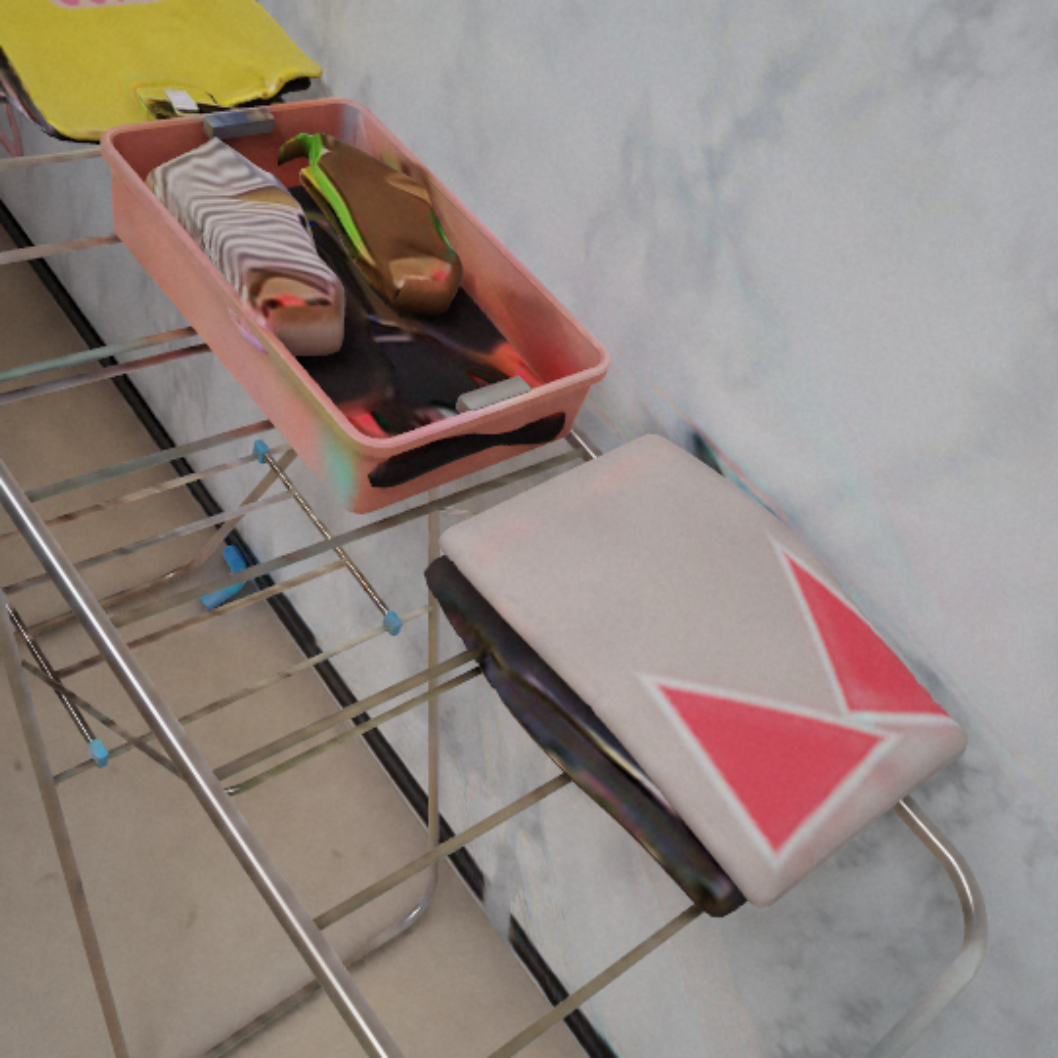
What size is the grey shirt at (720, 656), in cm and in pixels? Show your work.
Actual size ≈ 34.6 cm
Endpoints: (561, 475), (868, 825)
Apparent size = sqrt((868 - 561)^2 + (825 - 475)^2) = 466 px
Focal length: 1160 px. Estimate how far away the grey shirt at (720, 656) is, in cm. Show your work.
Depth = focal length * actual size / apparent size = 1160 * 34.6 / 466 = 86.1 cm
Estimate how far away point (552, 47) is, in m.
0.996
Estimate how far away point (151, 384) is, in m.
1.903
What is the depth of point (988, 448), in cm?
82.8
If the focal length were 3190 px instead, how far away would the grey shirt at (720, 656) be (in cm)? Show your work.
Depth = focal length * actual size / apparent size = 3190 * 34.6 / 466 = 236.9 cm
